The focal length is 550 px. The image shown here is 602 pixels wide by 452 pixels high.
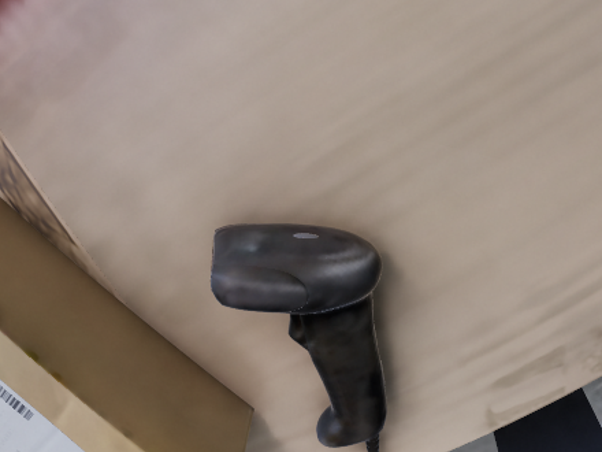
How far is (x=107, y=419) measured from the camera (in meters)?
0.273

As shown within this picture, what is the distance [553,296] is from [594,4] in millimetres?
176

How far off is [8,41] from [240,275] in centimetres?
21.7

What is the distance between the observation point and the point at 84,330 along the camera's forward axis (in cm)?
31.1

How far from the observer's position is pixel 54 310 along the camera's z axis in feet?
0.998

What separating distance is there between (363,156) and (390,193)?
0.027m

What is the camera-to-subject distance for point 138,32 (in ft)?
0.979

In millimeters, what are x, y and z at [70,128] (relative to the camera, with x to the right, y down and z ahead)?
(-144, -63, 322)

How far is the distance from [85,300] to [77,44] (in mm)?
162

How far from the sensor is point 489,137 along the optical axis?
298 mm

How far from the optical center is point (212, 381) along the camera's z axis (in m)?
0.365

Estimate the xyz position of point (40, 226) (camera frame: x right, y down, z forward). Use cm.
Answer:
(-17.7, -0.1, 34.7)

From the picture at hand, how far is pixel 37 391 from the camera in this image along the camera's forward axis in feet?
0.882

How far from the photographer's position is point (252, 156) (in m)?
0.317
